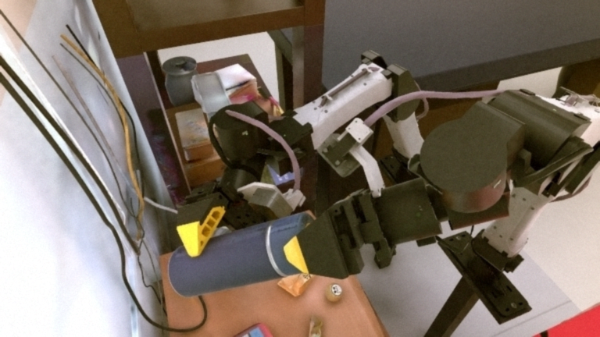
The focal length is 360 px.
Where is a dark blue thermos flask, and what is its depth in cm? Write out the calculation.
Position in the image: (217, 258)
Opposite edges: (219, 235), (231, 288)
Size in the image = √((231 - 219)² + (288 - 235)²) = 54 px
Real size ≈ 6.3 cm
Depth = focal length · real size / size in the image = 360 · 6.3 / 54 = 42.0 cm
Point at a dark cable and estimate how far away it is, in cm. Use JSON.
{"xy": [48, 115], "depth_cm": 36.7}
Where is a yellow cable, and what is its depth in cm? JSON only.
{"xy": [127, 143], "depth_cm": 61.7}
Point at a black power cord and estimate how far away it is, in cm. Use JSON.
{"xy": [37, 123], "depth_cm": 36.0}
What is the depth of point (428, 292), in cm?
123.9
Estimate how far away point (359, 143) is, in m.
0.35
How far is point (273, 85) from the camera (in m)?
2.16
